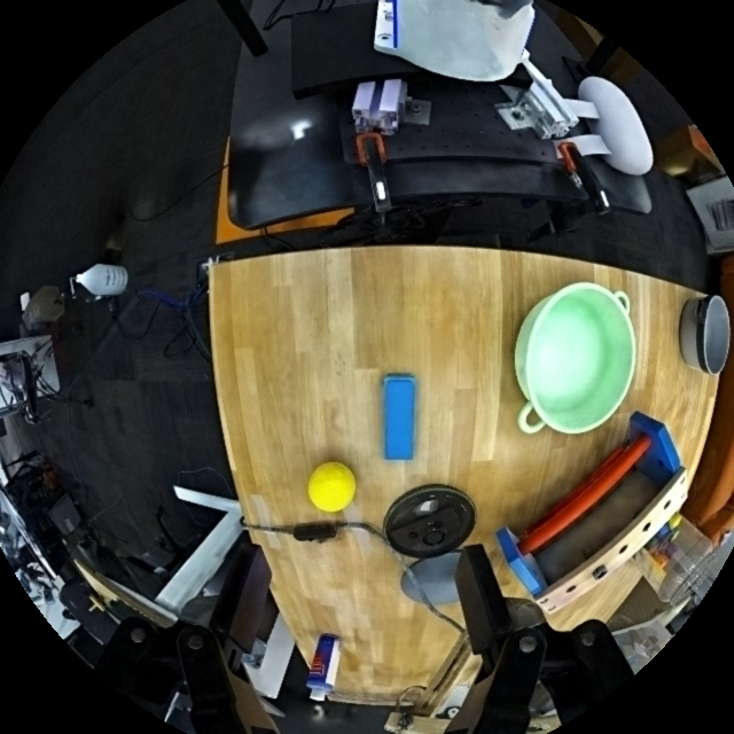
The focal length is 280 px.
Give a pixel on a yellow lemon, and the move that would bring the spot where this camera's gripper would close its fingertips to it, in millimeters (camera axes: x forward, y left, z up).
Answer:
(334, 486), offset (184, 33, -56)

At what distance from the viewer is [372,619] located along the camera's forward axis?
1.256 ft

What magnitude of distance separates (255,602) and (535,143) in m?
0.453

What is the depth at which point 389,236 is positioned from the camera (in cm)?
32.4

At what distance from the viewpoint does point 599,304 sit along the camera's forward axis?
233mm

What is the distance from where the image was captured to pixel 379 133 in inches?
9.42

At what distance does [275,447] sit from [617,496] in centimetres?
51.0

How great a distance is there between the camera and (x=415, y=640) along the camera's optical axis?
39.1cm

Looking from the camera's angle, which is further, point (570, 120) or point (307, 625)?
point (307, 625)

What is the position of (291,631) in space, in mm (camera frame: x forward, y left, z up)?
(421, 170, -599)

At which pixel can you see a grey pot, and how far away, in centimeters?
(684,340), 23.1 centimeters

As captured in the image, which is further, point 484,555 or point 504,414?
point 504,414

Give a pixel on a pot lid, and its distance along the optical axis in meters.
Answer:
(443, 522), 0.297 meters

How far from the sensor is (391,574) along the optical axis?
0.352 metres

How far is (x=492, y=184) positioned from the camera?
0.250m

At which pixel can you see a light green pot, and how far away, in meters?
(577, 323), 0.265 meters

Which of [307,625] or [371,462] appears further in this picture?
[307,625]

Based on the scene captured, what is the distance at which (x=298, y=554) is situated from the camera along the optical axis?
0.361 meters

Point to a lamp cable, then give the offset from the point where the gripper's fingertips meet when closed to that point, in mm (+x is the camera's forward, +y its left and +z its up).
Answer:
(303, 533), offset (239, 85, -157)

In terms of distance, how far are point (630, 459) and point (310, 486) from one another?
0.386m

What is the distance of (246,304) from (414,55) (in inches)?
13.50

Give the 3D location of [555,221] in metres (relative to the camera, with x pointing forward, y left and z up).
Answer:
(0.311, -0.278, 0.214)

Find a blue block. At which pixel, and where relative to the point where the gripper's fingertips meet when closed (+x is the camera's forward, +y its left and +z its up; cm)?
(401, 442), offset (20.5, -4.0, -1.1)
